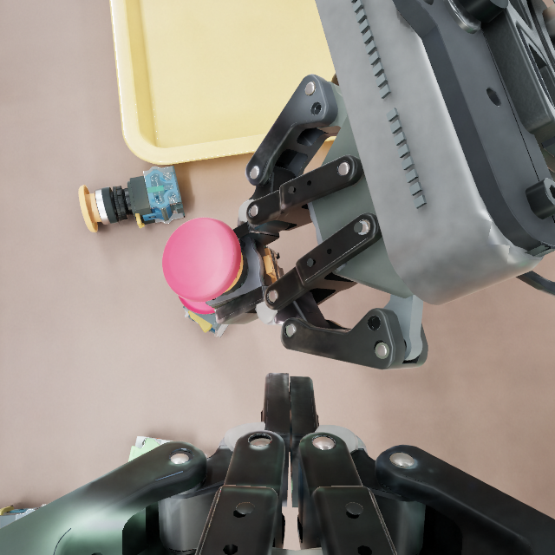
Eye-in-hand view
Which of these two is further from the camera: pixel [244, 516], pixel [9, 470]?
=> pixel [9, 470]
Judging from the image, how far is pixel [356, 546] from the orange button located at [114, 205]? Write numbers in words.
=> three hundred seventy-four millimetres
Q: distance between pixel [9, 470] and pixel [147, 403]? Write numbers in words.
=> one hundred nine millimetres
